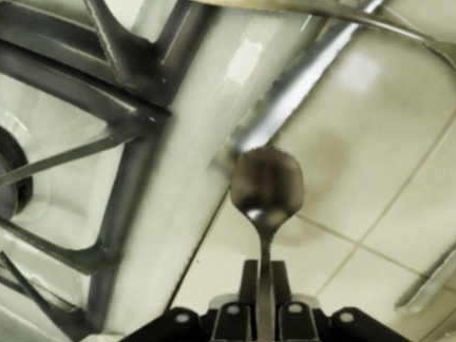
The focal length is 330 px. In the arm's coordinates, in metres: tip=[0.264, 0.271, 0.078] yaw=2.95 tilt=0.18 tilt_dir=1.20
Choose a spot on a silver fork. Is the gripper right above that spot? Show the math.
Silver fork: at (265, 117)
Spot straight below the gripper: (266, 240)
Gap right in the picture ~ -0.001 m
Gap up in the picture ~ 0.073 m
Picture right, in the arm's axes = (cos(yaw), sin(yaw)) = (cos(2.95), sin(2.95)) = (-0.982, 0.190)
Picture up, in the arm's axes = (-sin(yaw), cos(yaw)) = (-0.190, -0.982)
Move = gap right * picture right + gap up * picture up = -0.001 * (-0.982, 0.190) + 0.073 * (-0.190, -0.982) = (-0.013, -0.072) m
Target = tip + move = (0.264, 0.271) + (-0.013, -0.072) = (0.251, 0.199) m
Distance to move = sqrt((-0.013)**2 + (-0.072)**2) = 0.073 m
Lined up (within 0.02 m)? 0.073 >= 0.02, so no
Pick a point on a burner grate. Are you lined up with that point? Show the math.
Burner grate: at (82, 51)
Spot straight below the gripper: (266, 240)
Gap right in the picture ~ -0.094 m
Gap up in the picture ~ 0.112 m
Picture right, in the arm's axes = (cos(yaw), sin(yaw)) = (cos(2.95), sin(2.95)) = (-0.982, 0.190)
Picture up, in the arm's axes = (-sin(yaw), cos(yaw)) = (-0.190, -0.982)
Move = gap right * picture right + gap up * picture up = -0.094 * (-0.982, 0.190) + 0.112 * (-0.190, -0.982) = (0.071, -0.128) m
Target = tip + move = (0.264, 0.271) + (0.071, -0.128) = (0.335, 0.143) m
Distance to move = sqrt(0.071**2 + (-0.128)**2) = 0.146 m
Lined up (within 0.02 m)? 0.146 >= 0.02, so no
